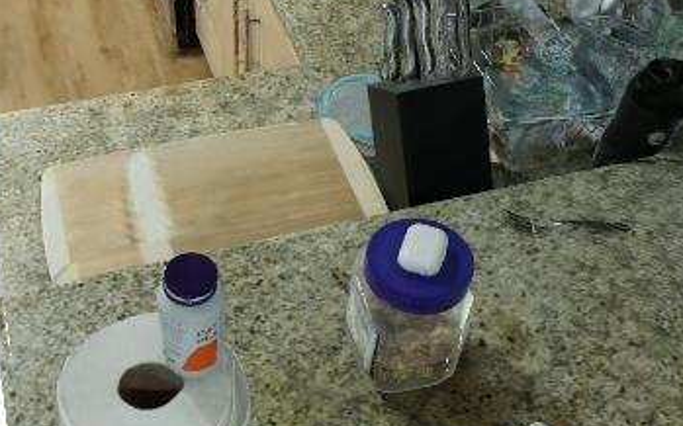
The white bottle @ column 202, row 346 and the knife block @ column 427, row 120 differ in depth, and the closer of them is the white bottle.
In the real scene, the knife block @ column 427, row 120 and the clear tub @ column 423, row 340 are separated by 0.403 m, point to point.
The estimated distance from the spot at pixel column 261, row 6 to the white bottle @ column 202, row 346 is 1.397 m.
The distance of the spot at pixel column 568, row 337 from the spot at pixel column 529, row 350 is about 0.055 m.
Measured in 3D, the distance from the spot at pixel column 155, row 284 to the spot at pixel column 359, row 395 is 0.285 m.
